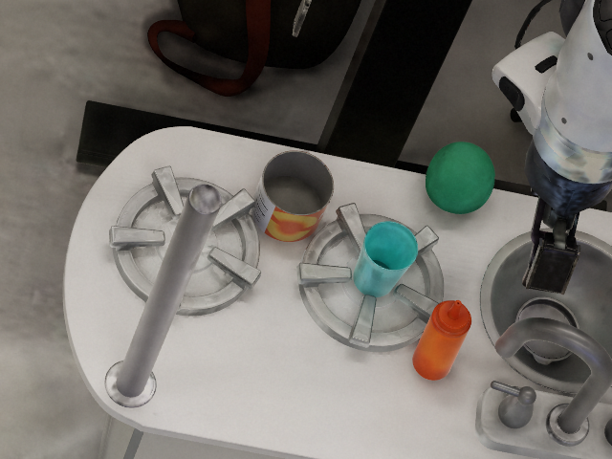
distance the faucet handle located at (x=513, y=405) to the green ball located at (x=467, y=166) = 0.2 m
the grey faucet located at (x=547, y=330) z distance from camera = 2.0 m
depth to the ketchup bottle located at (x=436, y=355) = 2.1 m
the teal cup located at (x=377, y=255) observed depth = 2.1 m
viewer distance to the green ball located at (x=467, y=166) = 2.1 m
